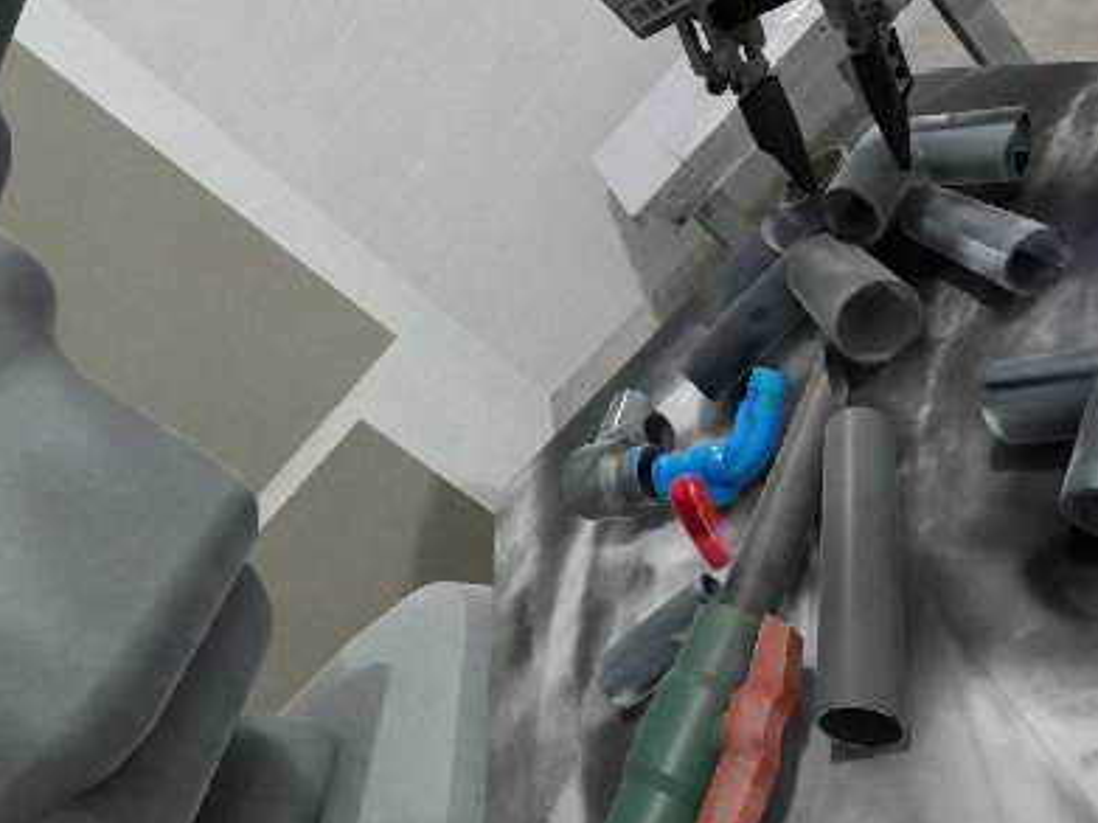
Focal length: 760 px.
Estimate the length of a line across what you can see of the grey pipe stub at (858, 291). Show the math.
Actual span ≈ 3.8 cm
Endpoints: (822, 328), (884, 266)
Span in pixels = √((884 − 822)² + (328 − 266)²) = 88 px
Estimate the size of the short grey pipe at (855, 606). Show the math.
Actual span ≈ 12.5 cm
Endpoints: (846, 407), (863, 746)
Span in pixels = √((863 − 846)² + (746 − 407)²) = 339 px
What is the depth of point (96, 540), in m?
0.341
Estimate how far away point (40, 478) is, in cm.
34.4
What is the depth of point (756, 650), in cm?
25.7
